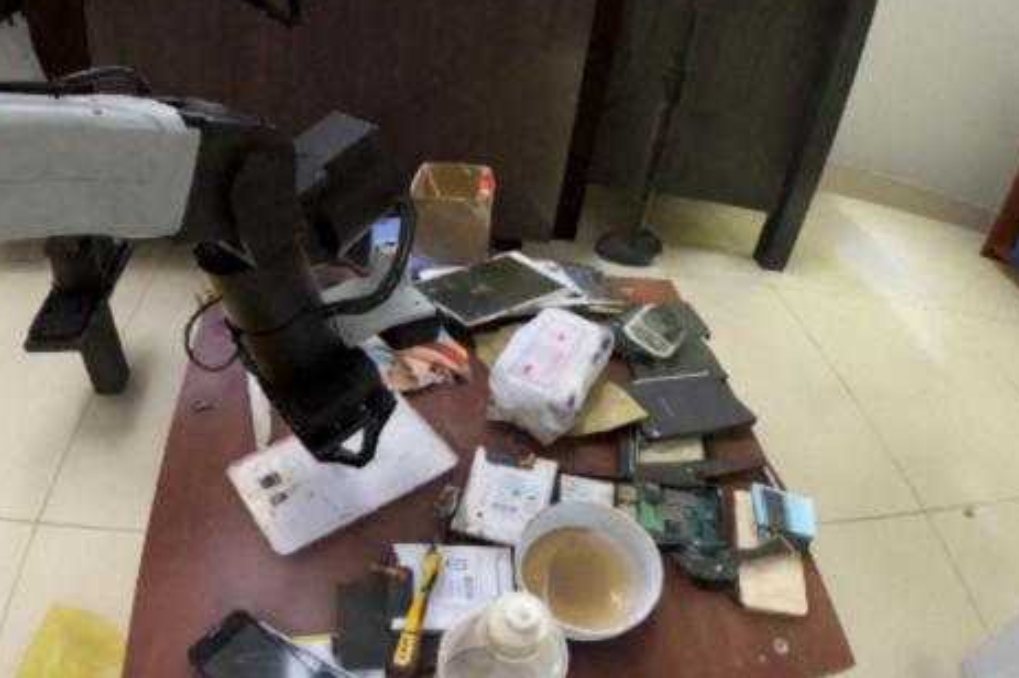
[INFO] the white cotton pack located at 557,381 breadth: 8.5 cm
[INFO] greater camera distance (the screen, the beige flat board located at 762,591): The screen
